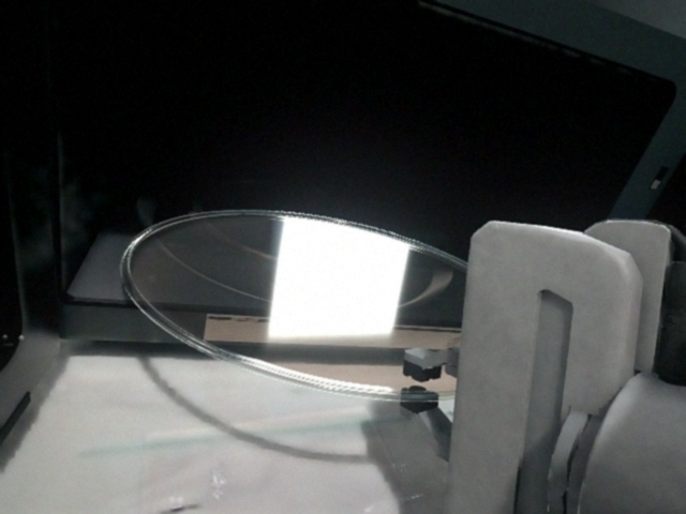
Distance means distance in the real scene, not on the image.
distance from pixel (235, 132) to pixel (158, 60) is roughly 13.9 cm
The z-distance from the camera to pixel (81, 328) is 31.3 cm.
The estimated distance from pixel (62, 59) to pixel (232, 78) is 41.7 cm.
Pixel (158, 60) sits 60.0 cm from the camera.
